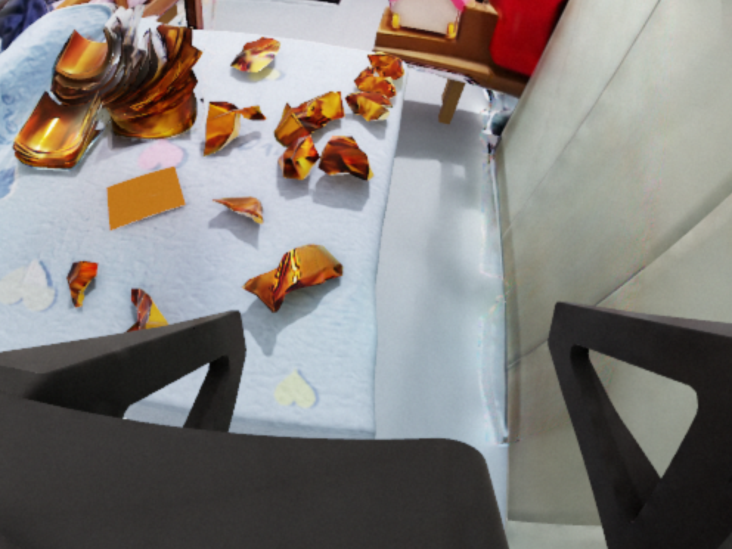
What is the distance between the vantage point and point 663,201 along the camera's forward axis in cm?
53.4

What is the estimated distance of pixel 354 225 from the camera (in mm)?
532

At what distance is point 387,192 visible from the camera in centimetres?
58.3

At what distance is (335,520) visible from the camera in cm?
2.9

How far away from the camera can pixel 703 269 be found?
1.444ft

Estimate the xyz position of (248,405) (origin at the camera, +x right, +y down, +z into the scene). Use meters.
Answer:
(-0.120, 0.134, 0.410)

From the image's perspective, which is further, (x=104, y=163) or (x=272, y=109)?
(x=272, y=109)

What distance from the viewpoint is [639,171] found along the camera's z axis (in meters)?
0.596

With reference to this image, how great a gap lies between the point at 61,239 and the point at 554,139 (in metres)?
1.016

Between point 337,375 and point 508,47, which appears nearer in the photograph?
point 337,375

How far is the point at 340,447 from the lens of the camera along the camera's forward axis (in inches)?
1.38

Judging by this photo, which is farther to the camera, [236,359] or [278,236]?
[278,236]

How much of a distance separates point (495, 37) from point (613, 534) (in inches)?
50.41

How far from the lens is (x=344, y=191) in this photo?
1.810 feet

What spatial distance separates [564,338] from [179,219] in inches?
19.45

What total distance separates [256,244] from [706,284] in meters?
0.584

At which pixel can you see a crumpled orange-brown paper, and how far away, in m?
(303, 273), 0.452 m

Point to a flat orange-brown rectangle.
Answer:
(155, 188)

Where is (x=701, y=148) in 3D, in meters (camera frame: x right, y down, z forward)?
(0.474, -0.175, 0.448)

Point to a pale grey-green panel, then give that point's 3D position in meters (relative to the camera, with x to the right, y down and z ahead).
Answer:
(616, 21), at (0.509, -0.512, 0.649)
